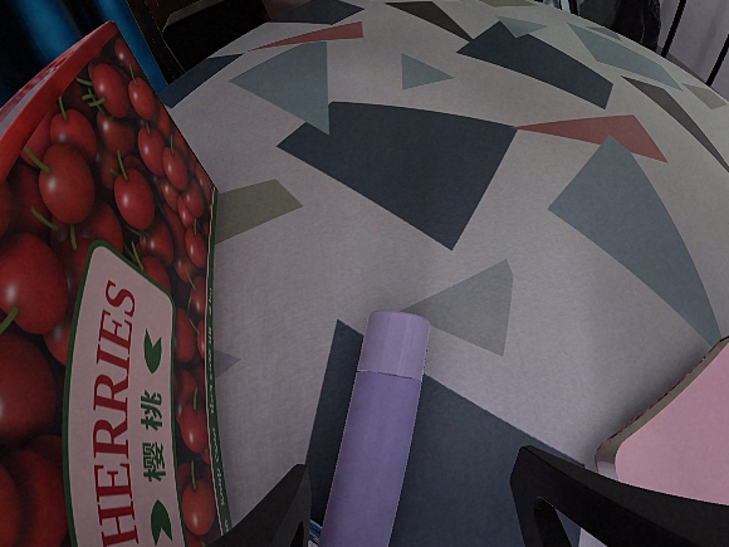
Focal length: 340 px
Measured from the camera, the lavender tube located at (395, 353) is 98 mm away.
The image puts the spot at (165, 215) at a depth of 123 mm.
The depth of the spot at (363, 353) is 102 mm.
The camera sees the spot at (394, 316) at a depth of 104 mm.
